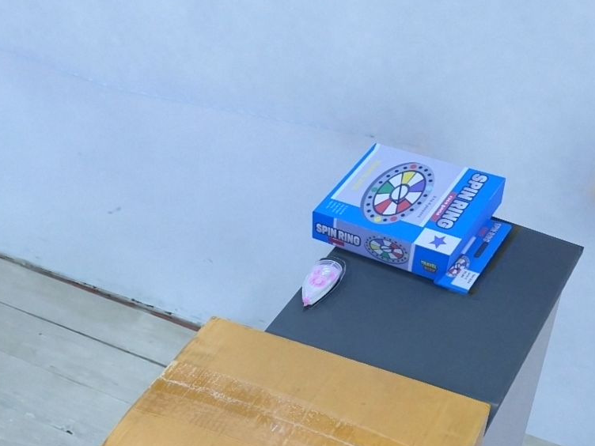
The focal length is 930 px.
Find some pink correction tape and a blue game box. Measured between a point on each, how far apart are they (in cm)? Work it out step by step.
Pink correction tape: at (319, 277), depth: about 125.5 cm
Blue game box: at (449, 247), depth: about 126.4 cm
Difference across the image: about 18.2 cm
Depth difference = 126.4 - 125.5 = 0.9 cm
Straight-line distance = sqrt(difference across the image^2 + depth difference^2) = sqrt(18.2^2 + 0.9^2) = 18.2 cm
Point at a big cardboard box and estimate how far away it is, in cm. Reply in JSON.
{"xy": [348, 444], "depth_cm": 100.3}
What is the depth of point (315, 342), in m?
1.188
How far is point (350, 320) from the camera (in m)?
1.220
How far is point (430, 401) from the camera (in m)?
1.057
